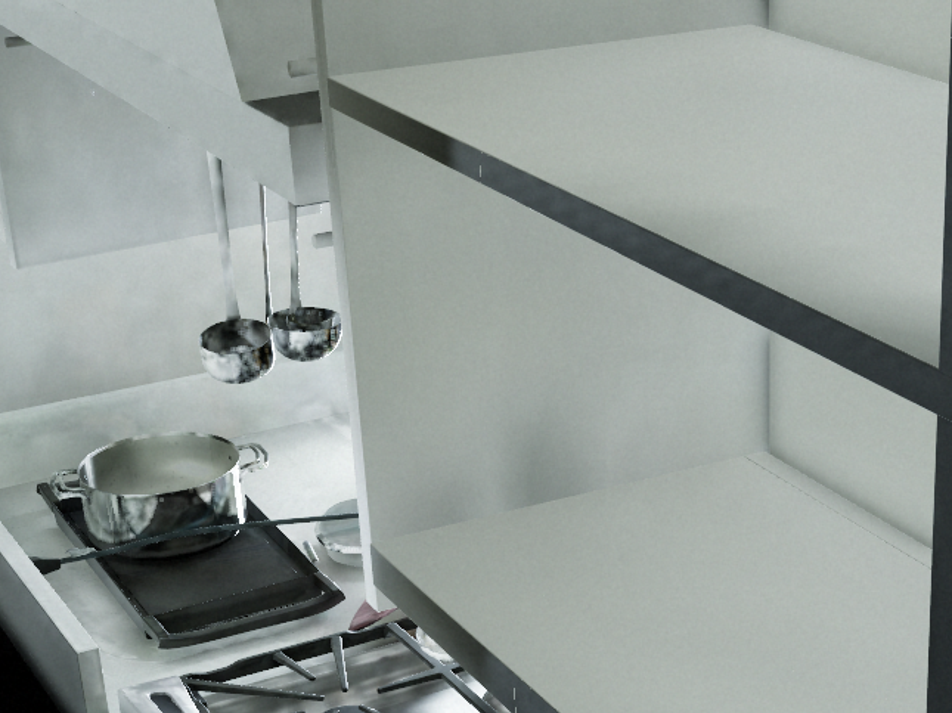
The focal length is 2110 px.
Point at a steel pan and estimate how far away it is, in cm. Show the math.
Pixel: (154, 474)
Edge pixels: (82, 500), (268, 464)
Apparent size = sqrt((268 - 82)^2 + (500 - 464)^2) = 189 px
Real size: about 22.6 cm
Distance = focal length * real size / apparent size = 2110 * 22.6 / 189 = 252.3 cm
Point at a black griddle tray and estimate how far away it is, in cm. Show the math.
Pixel: (254, 561)
Edge pixels: (121, 606), (317, 567)
Apparent size = sqrt((317 - 121)^2 + (606 - 567)^2) = 200 px
Real size: about 23.1 cm
Distance = focal length * real size / apparent size = 2110 * 23.1 / 200 = 243.7 cm
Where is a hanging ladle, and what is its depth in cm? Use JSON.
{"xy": [233, 362], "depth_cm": 209.3}
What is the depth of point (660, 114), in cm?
113.2
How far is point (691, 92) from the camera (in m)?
1.180
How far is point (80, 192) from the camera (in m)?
2.062
